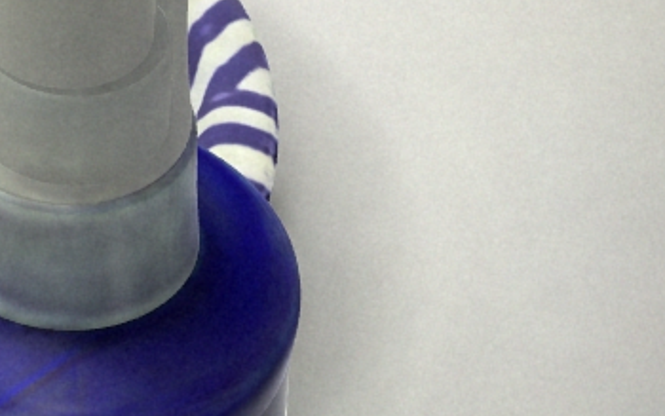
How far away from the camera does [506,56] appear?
2.065 ft

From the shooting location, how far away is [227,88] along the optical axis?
0.562 m

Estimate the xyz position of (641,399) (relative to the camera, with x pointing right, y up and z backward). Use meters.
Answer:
(0.049, -0.030, -0.574)

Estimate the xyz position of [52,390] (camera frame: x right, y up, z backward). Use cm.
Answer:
(-2.9, -1.9, -37.6)

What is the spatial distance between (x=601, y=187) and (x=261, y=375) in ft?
0.755

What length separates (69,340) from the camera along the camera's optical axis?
37.9 centimetres

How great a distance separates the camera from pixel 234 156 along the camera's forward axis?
0.551m

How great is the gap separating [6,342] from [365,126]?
0.241 metres

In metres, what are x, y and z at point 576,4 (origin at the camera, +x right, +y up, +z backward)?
(0.043, 0.036, -0.641)

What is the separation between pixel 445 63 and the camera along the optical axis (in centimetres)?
62.7

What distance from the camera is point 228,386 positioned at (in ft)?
1.251

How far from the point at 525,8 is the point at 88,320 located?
0.892 ft

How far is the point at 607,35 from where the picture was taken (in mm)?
635

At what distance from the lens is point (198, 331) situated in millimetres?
383

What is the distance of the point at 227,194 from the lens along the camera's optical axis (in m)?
0.399
